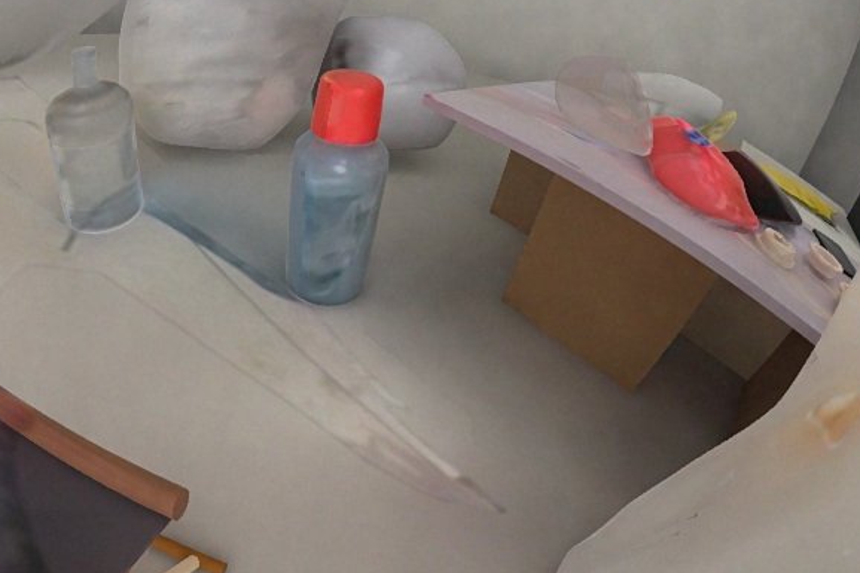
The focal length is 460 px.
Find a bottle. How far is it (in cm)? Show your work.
Position in the image: (323, 253)
Edge pixels: (290, 183), (383, 191)
Size in pixels = √((383 - 290)² + (191 - 183)²) = 93 px
True size ≈ 14.9 cm
Depth = focal length · true size / size in pixels = 460 · 14.9 / 93 = 73.7 cm
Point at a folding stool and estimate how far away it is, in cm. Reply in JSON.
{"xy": [54, 549], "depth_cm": 22.3}
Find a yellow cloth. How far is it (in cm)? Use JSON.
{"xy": [807, 195], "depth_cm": 81.4}
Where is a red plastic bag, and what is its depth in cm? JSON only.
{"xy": [692, 173], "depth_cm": 50.3}
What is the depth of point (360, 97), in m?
0.60
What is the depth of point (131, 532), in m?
0.26
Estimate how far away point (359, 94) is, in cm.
60.0
